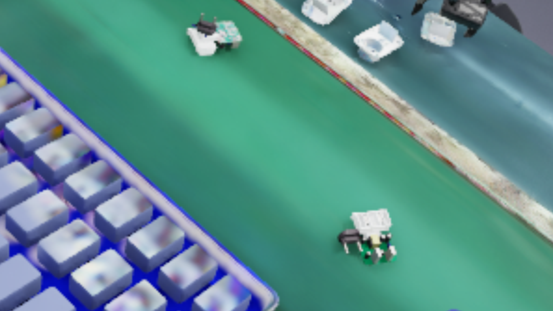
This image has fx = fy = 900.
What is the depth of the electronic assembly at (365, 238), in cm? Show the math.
Physical size ≈ 6.7 cm
Opposite edges: (362, 212), (369, 264)
Size in the image = √((369 - 362)² + (264 - 212)²) = 52 px
Depth = focal length × physical size / size in the image = 900 × 6.7 / 52 = 116.0 cm
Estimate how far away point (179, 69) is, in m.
1.285
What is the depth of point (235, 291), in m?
0.998
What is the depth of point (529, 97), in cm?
149.1
